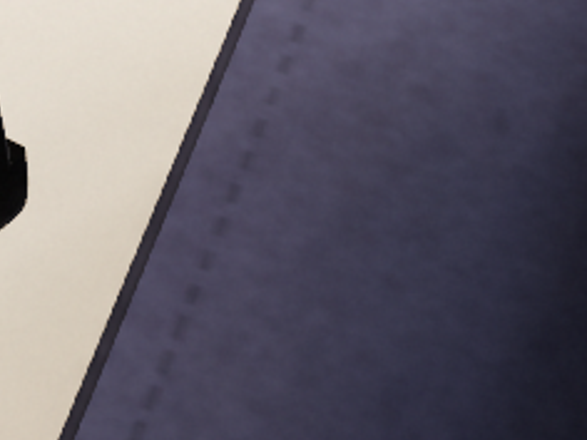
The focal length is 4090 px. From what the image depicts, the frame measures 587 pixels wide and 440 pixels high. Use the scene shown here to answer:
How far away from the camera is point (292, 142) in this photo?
828 millimetres

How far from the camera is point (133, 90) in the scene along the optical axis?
32.64 inches

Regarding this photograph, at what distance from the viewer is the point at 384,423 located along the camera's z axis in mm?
793

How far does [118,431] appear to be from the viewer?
0.779 metres

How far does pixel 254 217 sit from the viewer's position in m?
0.815

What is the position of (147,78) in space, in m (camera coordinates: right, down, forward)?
(-0.030, -0.029, 0.832)

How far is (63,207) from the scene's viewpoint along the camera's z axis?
0.808m

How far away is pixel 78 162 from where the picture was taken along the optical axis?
81.5cm

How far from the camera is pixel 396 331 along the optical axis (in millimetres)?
806

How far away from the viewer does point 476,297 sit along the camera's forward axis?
0.815 metres

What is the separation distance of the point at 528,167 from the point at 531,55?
29 mm

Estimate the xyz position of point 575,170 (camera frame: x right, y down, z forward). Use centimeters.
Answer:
(5.8, -1.0, 84.0)

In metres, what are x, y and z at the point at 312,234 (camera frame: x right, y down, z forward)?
(0.004, 0.003, 0.816)
